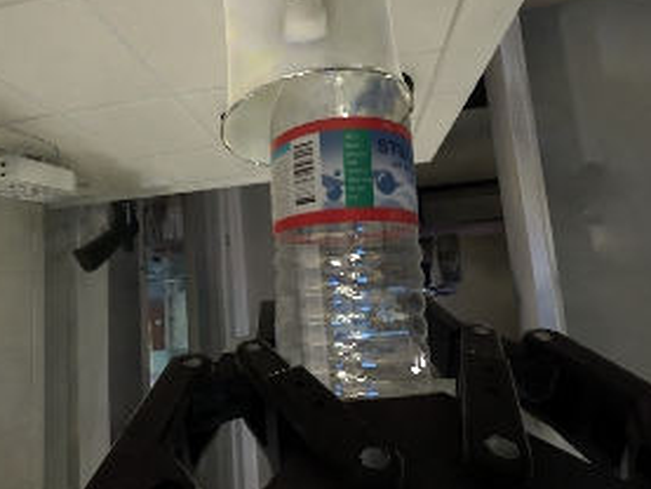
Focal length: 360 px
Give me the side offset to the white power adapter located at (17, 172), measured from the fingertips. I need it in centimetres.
Measured left/right from the fingertips, the white power adapter located at (17, 172) sits 29.2 cm to the left.
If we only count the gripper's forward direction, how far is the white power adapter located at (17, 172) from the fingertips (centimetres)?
Moving straight along its axis, the tool tip reaches the level of the white power adapter located at (17, 172) after 24.7 cm.
